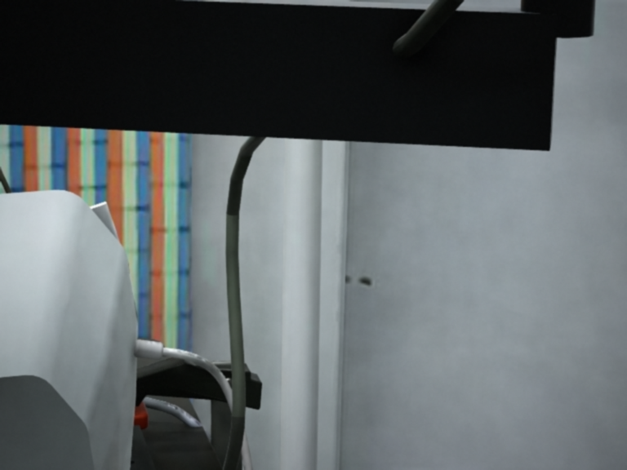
In this image, the depth of the point at (429, 384) is roughly 210 cm.
In this image, the depth of the point at (275, 330) is roughly 191 cm.
In this image, the depth of the point at (176, 292) is roughly 179 cm.
